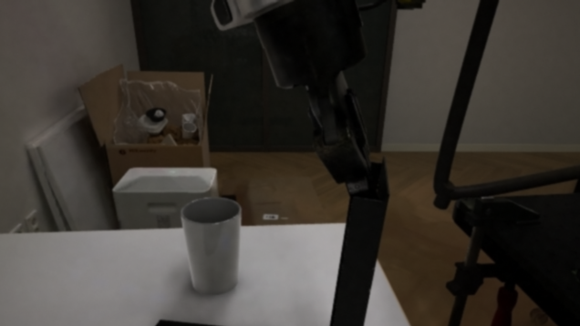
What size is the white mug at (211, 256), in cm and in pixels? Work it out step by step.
Physical span ≈ 14.5 cm
Endpoints: (211, 197), (211, 294)
Span in pixels = 294 − 197 = 97 px
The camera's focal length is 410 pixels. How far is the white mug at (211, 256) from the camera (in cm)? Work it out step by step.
Distance from the camera = focal length × physical span ÷ span in pixels = 410 × 14.5 ÷ 97 = 61.3 cm
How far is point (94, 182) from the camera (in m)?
1.90
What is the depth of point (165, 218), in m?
1.49
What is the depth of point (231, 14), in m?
0.32
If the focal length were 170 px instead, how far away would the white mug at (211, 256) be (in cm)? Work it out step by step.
Distance from the camera = focal length × physical span ÷ span in pixels = 170 × 14.5 ÷ 97 = 25.4 cm
